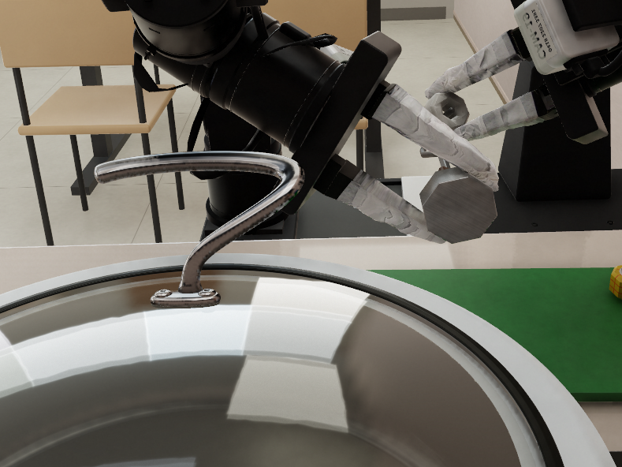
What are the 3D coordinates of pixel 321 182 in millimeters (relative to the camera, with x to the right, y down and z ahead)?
(6, -29, 471)

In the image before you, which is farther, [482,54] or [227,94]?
[482,54]

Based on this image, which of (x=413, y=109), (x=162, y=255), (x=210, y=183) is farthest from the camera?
(x=210, y=183)

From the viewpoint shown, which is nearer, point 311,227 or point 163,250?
point 163,250

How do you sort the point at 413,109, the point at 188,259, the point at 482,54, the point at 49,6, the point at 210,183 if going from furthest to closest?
the point at 49,6 > the point at 210,183 > the point at 482,54 > the point at 413,109 > the point at 188,259

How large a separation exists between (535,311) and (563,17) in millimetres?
238

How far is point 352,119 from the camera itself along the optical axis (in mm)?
446

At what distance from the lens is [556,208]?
85.4 centimetres

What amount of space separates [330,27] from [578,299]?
174.8 cm

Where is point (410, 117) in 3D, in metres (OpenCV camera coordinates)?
(0.055, -0.064, 0.447)

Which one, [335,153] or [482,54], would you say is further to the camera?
[482,54]

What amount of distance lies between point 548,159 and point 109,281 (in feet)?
1.826

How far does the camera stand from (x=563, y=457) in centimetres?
29.9

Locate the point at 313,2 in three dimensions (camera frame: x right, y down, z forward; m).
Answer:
(0.006, -0.627, 2.198)

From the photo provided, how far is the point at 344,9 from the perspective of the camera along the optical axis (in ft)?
7.223

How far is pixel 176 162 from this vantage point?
0.411m

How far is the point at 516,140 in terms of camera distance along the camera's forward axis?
2.813 feet

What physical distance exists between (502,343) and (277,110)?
0.177 metres

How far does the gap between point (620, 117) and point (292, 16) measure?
947 mm

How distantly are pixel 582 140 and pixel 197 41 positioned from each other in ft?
0.823

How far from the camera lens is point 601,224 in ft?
2.709

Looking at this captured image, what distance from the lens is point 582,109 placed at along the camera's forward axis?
0.490 meters

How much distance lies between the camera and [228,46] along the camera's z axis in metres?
0.432
